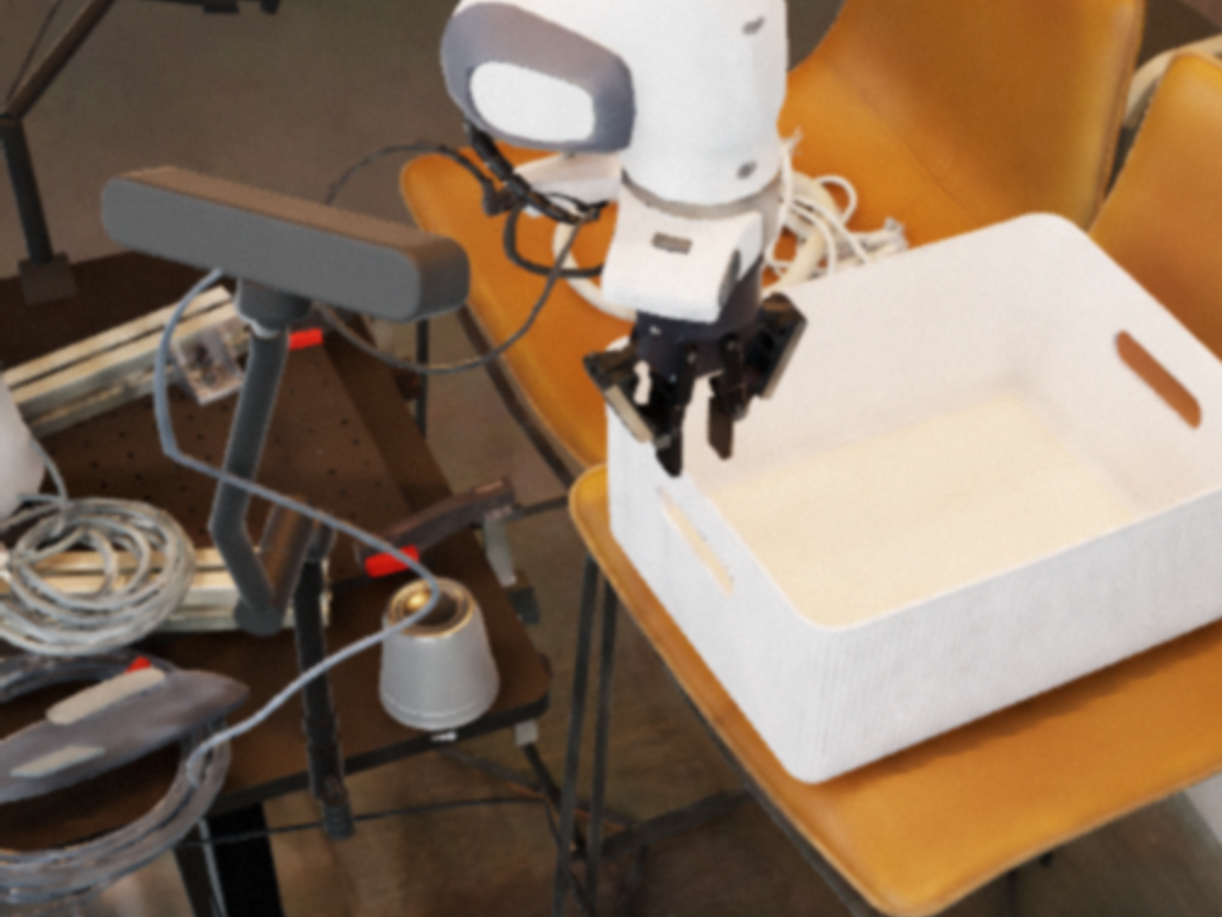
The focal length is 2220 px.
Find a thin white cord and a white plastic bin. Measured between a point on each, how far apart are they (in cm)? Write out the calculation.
Thin white cord: at (792, 204), depth ≈ 188.8 cm
White plastic bin: at (816, 574), depth ≈ 154.7 cm
Offset in the image plane ≈ 30.3 cm
Depth offset = 188.8 − 154.7 = 34.1 cm
Distance = √(offset in the image plane² + depth offset²) = √(30.3² + 34.1²) = 45.6 cm
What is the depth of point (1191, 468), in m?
1.554
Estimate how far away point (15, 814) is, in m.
1.362
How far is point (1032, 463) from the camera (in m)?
1.648
